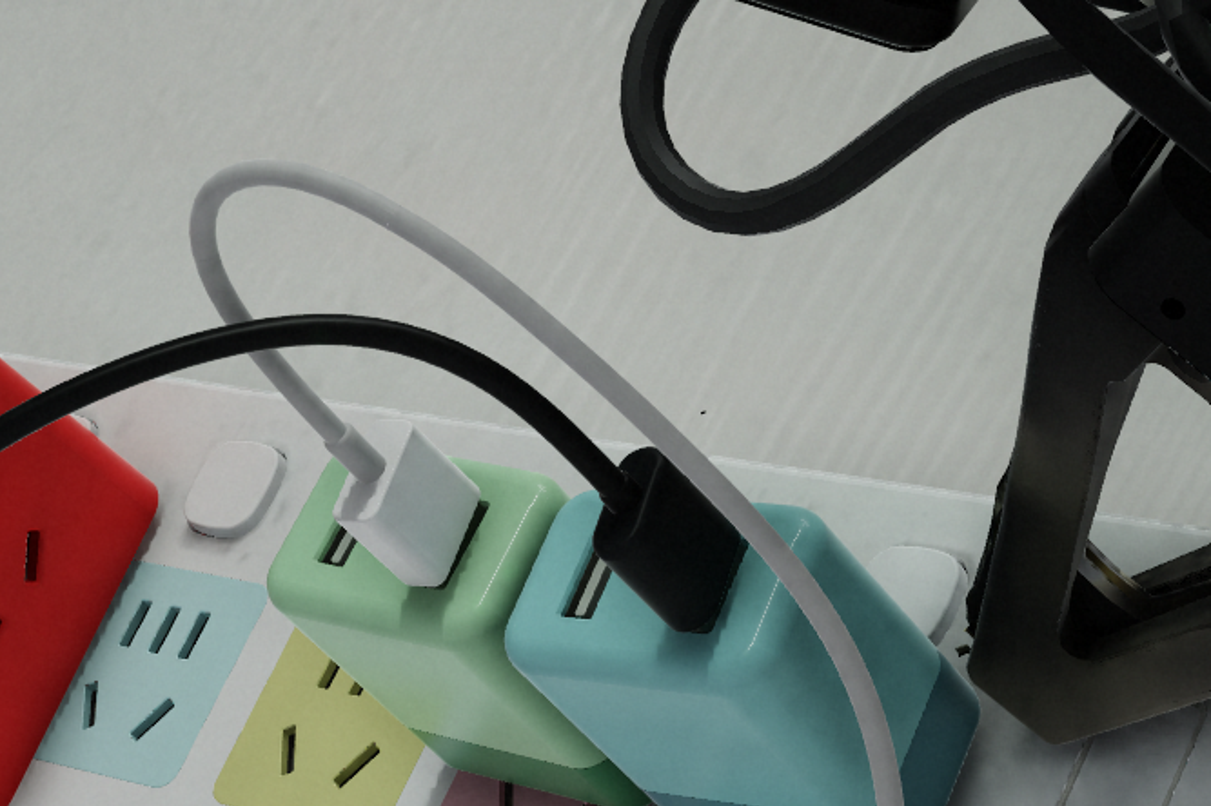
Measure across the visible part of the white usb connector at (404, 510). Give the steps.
Physical size ≈ 1.5 cm
Endpoints: (368, 549), (450, 461)
Size in the image = sqrt((450 - 368)^2 + (549 - 461)^2) = 120 px
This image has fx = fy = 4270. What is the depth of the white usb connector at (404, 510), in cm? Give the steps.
Depth = focal length * physical size / size in the image = 4270 * 1.5 / 120 = 53.4 cm
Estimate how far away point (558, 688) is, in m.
0.517
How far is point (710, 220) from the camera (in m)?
0.446
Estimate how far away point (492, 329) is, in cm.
66.5
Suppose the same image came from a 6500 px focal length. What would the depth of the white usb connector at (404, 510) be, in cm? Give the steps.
Depth = focal length * physical size / size in the image = 6500 * 1.5 / 120 = 81.2 cm
